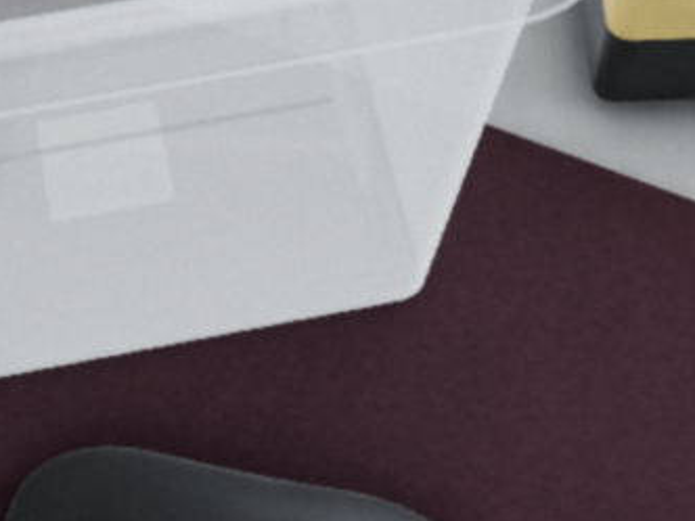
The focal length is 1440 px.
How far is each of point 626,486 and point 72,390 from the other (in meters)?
0.166

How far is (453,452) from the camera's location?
1.378ft

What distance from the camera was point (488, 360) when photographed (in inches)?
17.13

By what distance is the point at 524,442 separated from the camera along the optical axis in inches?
16.62

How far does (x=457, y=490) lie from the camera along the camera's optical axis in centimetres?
41.4

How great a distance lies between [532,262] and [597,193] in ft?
0.111

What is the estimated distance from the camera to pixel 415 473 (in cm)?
41.7

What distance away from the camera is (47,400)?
0.426m

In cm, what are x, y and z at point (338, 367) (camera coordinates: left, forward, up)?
(0.3, 43.3, -3.2)

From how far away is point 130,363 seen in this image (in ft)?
1.421

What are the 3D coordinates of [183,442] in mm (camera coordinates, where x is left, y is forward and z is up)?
(48, 420, -54)

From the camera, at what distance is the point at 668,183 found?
47.1 centimetres

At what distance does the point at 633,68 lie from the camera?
0.465m

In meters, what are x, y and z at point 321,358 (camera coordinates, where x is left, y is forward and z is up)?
(0.008, 0.435, -0.030)

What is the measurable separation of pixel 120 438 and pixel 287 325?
0.203 feet
